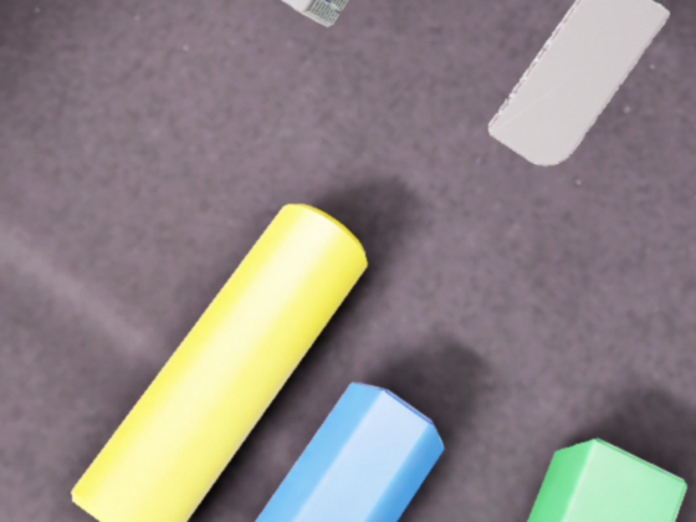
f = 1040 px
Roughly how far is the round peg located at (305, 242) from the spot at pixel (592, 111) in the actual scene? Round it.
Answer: 6 cm
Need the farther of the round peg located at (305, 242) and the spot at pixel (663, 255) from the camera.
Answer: The spot at pixel (663, 255)
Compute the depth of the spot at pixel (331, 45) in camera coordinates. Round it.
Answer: 18 cm
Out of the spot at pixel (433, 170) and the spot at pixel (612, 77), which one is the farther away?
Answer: The spot at pixel (433, 170)
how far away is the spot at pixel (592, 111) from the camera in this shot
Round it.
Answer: 10 cm
